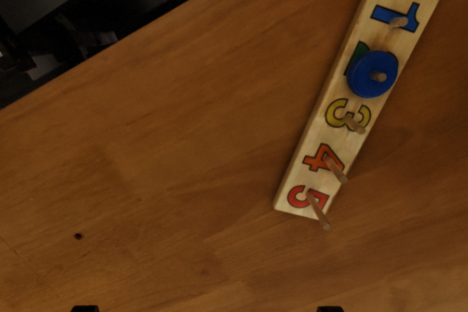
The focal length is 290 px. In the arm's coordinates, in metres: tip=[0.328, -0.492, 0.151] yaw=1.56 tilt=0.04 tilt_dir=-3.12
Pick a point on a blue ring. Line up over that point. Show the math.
Blue ring: pixel (361, 78)
Going straight down, the gripper lands at: (206, 127)
Gap right in the picture: about 0.125 m
Gap up in the picture: about 0.050 m
Picture right, in the arm's axes = (cos(yaw), sin(yaw)) = (cos(1.56), sin(1.56)) = (0.011, 1.000)
Picture up, in the arm's axes = (-sin(yaw), cos(yaw)) = (-1.000, 0.011)
Move = gap right * picture right + gap up * picture up = 0.125 * (0.011, 1.000) + 0.050 * (-1.000, 0.011) = (-0.049, 0.126) m
Goal = tip + move = (0.328, -0.492) + (-0.049, 0.126) = (0.279, -0.366) m
Distance to move = sqrt((-0.049)^2 + 0.126^2) = 0.135 m
Lined up already (within 0.02 m)? 0.135 >= 0.02, so no
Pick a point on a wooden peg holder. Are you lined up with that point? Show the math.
Wooden peg holder: pixel (327, 136)
Going straight down, the gripper lands at: (206, 127)
Gap right in the picture: about 0.112 m
Gap up in the picture: about -0.004 m
Picture right, in the arm's axes = (cos(yaw), sin(yaw)) = (cos(1.56), sin(1.56)) = (0.011, 1.000)
Picture up, in the arm's axes = (-sin(yaw), cos(yaw)) = (-1.000, 0.011)
Move = gap right * picture right + gap up * picture up = 0.112 * (0.011, 1.000) + (-0.004) * (-1.000, 0.011) = (0.005, 0.112) m
Goal = tip + move = (0.328, -0.492) + (0.005, 0.112) = (0.333, -0.380) m
Distance to move = sqrt(0.005^2 + 0.112^2) = 0.112 m
Lined up (within 0.02 m)? 0.112 >= 0.02, so no
